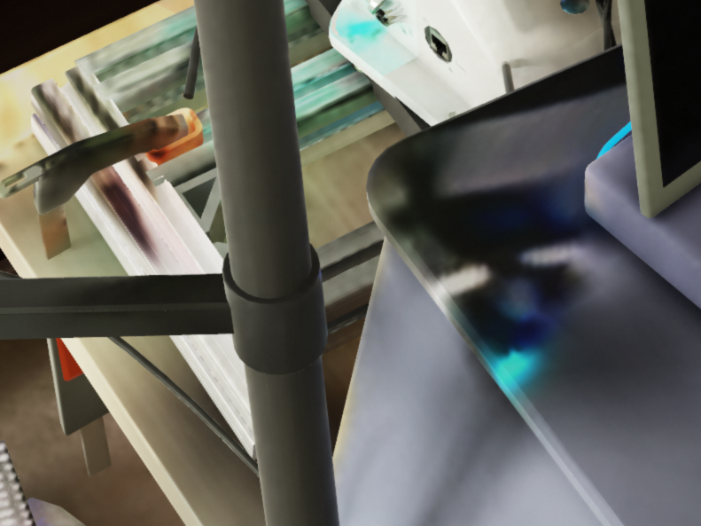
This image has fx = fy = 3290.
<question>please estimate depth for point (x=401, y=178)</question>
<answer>Approximately 1.60 m.</answer>
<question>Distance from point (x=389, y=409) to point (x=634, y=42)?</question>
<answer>About 0.27 m apart.</answer>
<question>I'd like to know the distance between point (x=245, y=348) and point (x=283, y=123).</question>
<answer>Somewhere around 0.15 m.</answer>
